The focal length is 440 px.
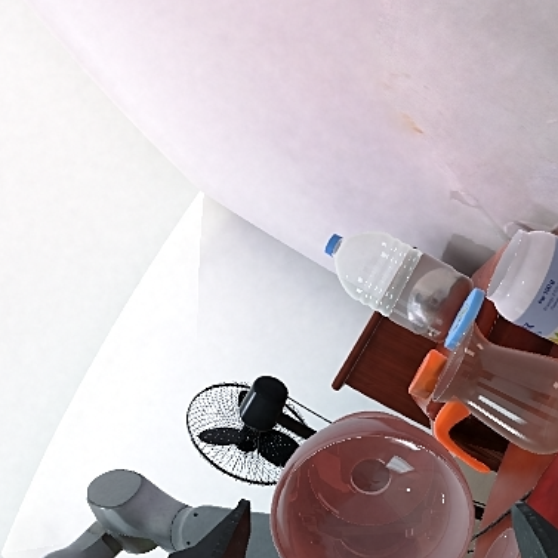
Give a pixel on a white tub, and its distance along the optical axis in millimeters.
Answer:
(552,281), 487 millimeters

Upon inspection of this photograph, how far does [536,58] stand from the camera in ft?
1.220

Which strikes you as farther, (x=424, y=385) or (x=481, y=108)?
(x=424, y=385)

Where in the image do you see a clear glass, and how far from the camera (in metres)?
(344, 536), 0.161 metres

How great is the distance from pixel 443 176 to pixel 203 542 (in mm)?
811

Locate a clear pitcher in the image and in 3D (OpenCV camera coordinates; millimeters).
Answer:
(518, 409), at (263, 161, 445)

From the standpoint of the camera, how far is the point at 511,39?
0.371 metres

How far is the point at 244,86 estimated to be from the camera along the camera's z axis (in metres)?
0.977

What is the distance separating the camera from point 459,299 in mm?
787

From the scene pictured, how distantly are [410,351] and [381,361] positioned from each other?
7.7cm

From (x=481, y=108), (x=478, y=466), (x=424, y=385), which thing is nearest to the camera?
(x=478, y=466)

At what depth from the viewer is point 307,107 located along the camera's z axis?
2.880 ft

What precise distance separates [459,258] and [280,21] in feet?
2.893

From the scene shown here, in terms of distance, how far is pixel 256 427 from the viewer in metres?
1.321

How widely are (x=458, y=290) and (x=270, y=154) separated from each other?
832 mm

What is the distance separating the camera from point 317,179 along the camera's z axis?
1.345 metres

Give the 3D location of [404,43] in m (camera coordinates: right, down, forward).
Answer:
(0.155, -0.300, 0.494)

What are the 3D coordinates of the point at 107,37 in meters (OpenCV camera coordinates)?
(-0.627, -0.775, 1.292)

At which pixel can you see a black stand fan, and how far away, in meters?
[261, 403], 1.287 meters

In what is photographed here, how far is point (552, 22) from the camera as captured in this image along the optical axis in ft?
1.027

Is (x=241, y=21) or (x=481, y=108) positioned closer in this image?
(x=481, y=108)
